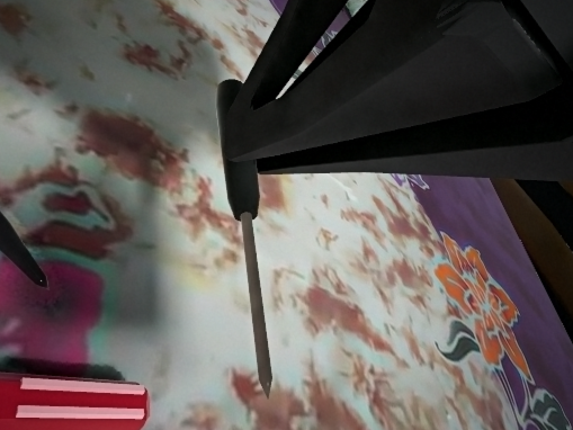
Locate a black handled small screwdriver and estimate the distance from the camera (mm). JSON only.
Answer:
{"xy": [242, 180], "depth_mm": 114}

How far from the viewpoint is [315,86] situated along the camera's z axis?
0.264 feet

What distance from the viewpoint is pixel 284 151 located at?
101 millimetres

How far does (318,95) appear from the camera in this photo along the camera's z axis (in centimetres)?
7.9

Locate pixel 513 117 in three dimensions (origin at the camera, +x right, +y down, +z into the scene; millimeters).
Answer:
(37, -16, 76)

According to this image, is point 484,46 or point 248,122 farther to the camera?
point 248,122

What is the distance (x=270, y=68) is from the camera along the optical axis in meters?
0.105

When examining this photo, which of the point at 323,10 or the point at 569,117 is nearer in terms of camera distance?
the point at 569,117

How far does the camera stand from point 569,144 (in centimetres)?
7.1

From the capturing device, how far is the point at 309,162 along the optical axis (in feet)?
0.350

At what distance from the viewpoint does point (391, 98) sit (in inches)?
2.68

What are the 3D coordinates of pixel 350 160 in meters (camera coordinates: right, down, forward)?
(0.014, -0.012, 0.098)

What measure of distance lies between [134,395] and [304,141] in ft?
0.219

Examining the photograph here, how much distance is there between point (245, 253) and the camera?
106 millimetres

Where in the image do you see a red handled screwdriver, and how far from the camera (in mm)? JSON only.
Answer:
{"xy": [74, 401], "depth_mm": 90}

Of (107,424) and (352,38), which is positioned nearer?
(352,38)

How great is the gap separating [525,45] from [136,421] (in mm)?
98

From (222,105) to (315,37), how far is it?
1.47 inches

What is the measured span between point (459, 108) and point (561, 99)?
0.018 metres
